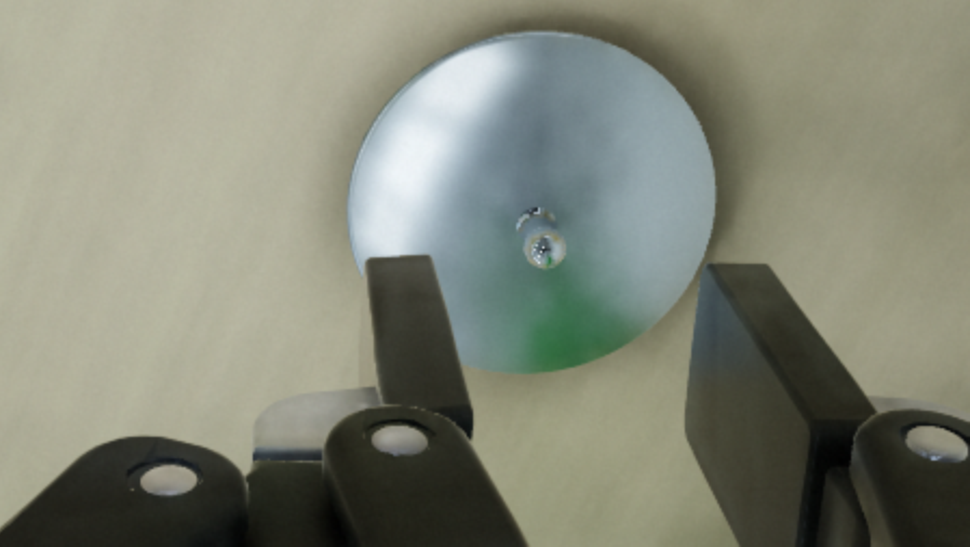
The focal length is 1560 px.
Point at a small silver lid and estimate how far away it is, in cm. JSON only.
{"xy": [567, 251], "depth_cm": 21.1}
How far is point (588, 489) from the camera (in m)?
0.240
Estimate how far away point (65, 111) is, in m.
0.220
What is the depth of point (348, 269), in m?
0.228
